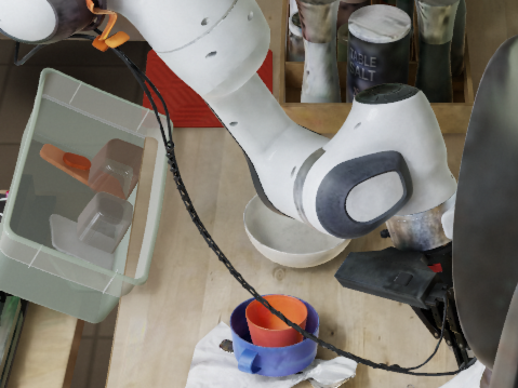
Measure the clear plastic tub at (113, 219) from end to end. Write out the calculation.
Physical size ≈ 7.5 cm
Endpoints: (91, 246), (116, 196)
Size in pixels = √((116 - 91)² + (246 - 196)²) = 56 px
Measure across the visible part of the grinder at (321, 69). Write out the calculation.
Physical size ≈ 4.5 cm
Endpoints: (304, 69), (337, 69)
Size in pixels = 337 - 304 = 33 px
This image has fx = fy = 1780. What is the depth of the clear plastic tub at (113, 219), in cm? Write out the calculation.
Depth = focal length × physical size / size in pixels = 1780 × 7.5 / 56 = 238.4 cm
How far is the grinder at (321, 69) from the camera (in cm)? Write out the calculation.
Depth = focal length × physical size / size in pixels = 1780 × 4.5 / 33 = 242.7 cm
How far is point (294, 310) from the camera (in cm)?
214.0
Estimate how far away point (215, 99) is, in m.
1.842
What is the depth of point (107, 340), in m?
3.434
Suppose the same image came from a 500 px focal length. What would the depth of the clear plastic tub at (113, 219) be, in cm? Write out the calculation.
Depth = focal length × physical size / size in pixels = 500 × 7.5 / 56 = 67.0 cm
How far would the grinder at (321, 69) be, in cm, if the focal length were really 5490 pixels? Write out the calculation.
Depth = focal length × physical size / size in pixels = 5490 × 4.5 / 33 = 748.6 cm
